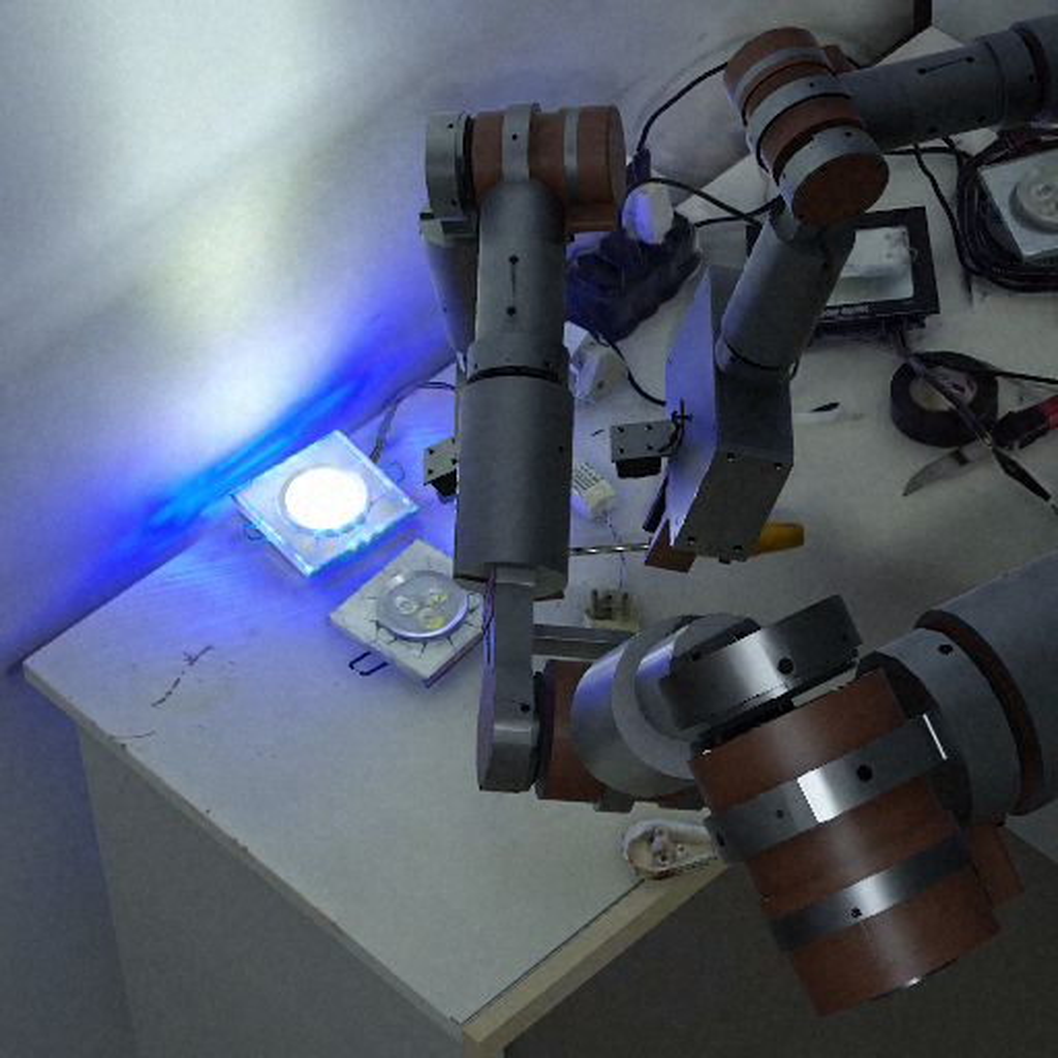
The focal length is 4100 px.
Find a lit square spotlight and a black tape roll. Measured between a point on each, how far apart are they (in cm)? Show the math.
Lit square spotlight: at (302, 505), depth ≈ 249.0 cm
Black tape roll: at (906, 379), depth ≈ 253.8 cm
Offset across the image ≈ 37.9 cm
Depth offset = 253.8 - 249.0 = 4.8 cm
Straight-line distance = sqrt(offset across the image^2 + depth offset^2) = sqrt(37.9^2 + 4.8^2) = 38.2 cm
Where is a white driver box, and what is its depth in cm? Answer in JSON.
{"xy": [596, 499], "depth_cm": 248.6}
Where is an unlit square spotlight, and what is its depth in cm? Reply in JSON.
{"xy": [437, 635], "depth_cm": 241.1}
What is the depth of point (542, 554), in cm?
202.4
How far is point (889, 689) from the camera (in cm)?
165.8
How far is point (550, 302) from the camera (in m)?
2.078
